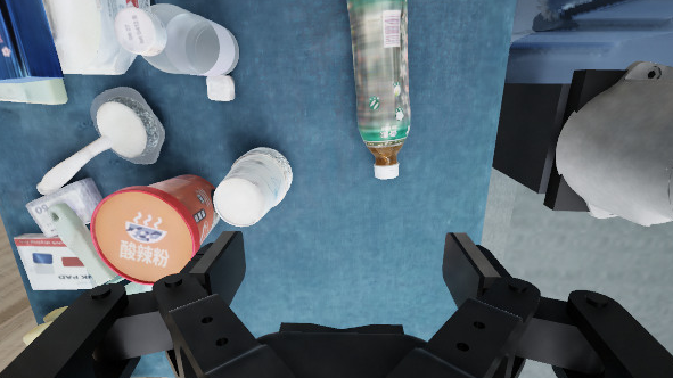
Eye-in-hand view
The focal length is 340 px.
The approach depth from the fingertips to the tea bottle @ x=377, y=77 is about 25.5 cm.
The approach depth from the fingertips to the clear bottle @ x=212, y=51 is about 22.4 cm.
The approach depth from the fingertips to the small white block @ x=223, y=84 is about 28.8 cm.
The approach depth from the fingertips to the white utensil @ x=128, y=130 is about 27.8 cm.
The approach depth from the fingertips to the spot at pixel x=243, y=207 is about 20.0 cm.
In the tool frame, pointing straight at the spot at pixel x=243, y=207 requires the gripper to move down.
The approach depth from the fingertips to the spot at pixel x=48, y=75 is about 17.4 cm.
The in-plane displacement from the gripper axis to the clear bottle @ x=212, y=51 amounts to 13.0 cm to the left and 9.7 cm up.
